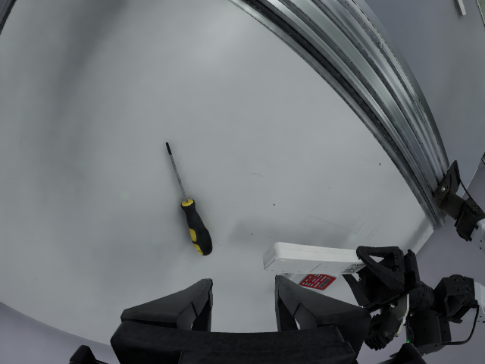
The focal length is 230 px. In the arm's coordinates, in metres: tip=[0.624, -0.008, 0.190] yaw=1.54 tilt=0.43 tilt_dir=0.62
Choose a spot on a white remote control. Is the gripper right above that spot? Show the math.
White remote control: pixel (342, 260)
Going straight down, the gripper lands at: (208, 179)
Gap right in the image ≈ 0.134 m
Gap up in the image ≈ -0.071 m
Image right, in the arm's axes = (cos(yaw), sin(yaw)) = (cos(1.54), sin(1.54)) = (0.031, 1.000)
Image up, in the arm's axes = (-sin(yaw), cos(yaw)) = (-1.000, 0.031)
Move = gap right × image right + gap up × image up = 0.134 × (0.031, 1.000) + (-0.071) × (-1.000, 0.031) = (0.075, 0.132) m
Goal = tip + move = (0.624, -0.008) + (0.075, 0.132) = (0.699, 0.124) m
Length of the move = √(0.075² + 0.132²) = 0.152 m
Lined up (within 0.02 m)? 0.152 ≥ 0.02, so no
